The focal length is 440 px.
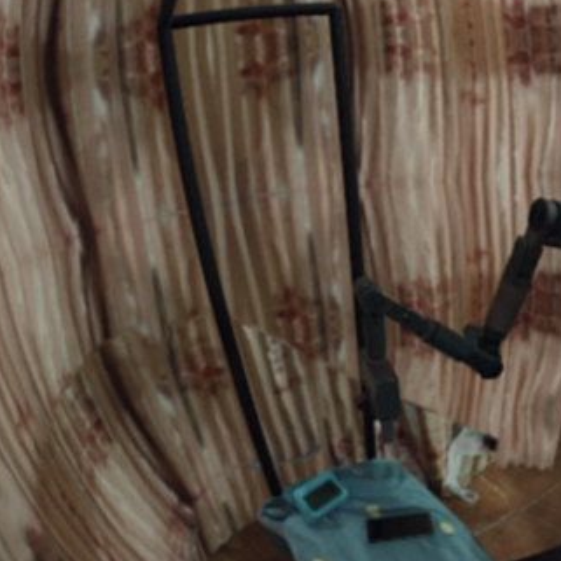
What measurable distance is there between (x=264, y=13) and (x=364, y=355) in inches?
29.60

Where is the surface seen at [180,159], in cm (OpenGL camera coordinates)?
(-21.1, 24.8, -88.9)

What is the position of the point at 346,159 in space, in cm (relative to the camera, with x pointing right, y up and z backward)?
(14.4, 26.9, -95.7)

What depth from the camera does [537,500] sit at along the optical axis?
1.362 metres

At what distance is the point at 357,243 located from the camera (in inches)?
40.24

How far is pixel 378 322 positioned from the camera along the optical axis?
0.791 m

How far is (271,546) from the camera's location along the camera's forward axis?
1450mm

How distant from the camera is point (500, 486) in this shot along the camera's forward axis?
1.489 m

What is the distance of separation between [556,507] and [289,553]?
1079 mm

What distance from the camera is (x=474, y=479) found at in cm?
156.6

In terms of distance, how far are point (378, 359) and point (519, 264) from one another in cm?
33.8

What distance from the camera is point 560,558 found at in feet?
2.859

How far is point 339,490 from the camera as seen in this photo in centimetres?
108.4

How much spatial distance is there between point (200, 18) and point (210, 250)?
0.502 metres
